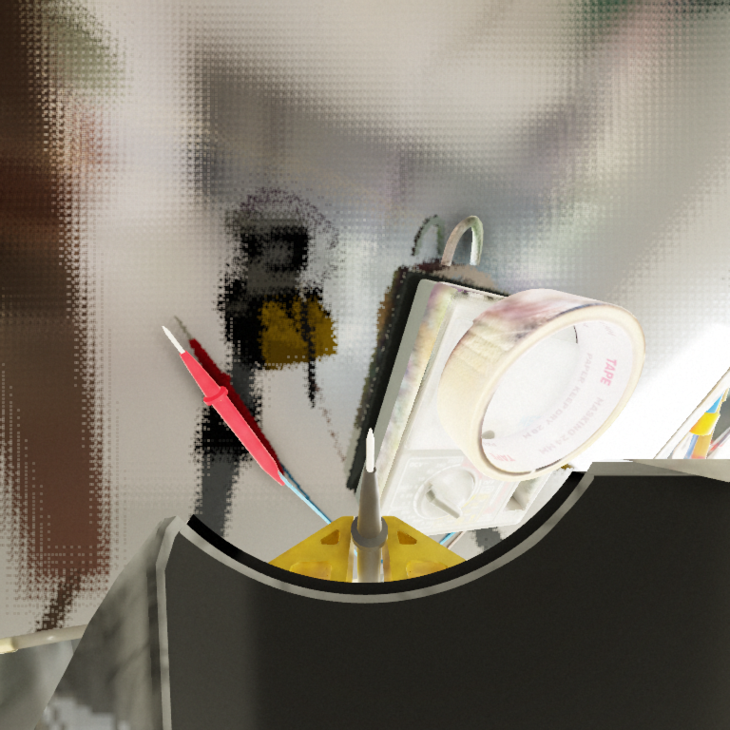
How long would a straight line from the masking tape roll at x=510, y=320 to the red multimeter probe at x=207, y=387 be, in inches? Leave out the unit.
5.2
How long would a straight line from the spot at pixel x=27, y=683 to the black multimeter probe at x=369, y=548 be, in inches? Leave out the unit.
27.4
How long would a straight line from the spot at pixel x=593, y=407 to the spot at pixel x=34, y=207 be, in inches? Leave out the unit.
9.7
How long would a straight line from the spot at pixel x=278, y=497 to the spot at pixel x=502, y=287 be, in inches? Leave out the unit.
7.3
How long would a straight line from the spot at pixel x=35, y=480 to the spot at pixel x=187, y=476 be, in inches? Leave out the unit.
2.5
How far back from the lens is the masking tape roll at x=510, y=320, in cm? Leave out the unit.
11.4
